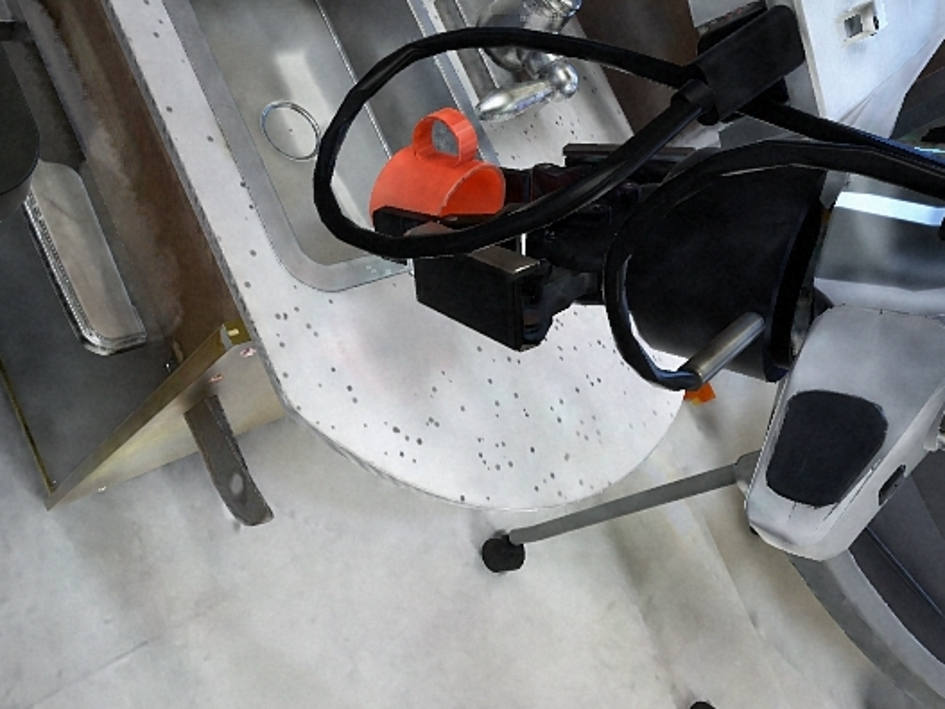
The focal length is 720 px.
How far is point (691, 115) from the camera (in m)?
0.14
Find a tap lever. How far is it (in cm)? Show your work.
Pixel: (554, 69)
Edges: (480, 99), (573, 69)
Size in pixels = √((573 − 480)² + (99 − 69)²) = 98 px
Actual size ≈ 6.4 cm
Distance = focal length × actual size ÷ size in pixels = 720 × 6.4 ÷ 98 = 47.0 cm
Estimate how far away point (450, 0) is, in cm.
47.8
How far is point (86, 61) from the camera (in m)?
0.38
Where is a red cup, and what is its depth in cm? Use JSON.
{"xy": [477, 191], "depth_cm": 34.6}
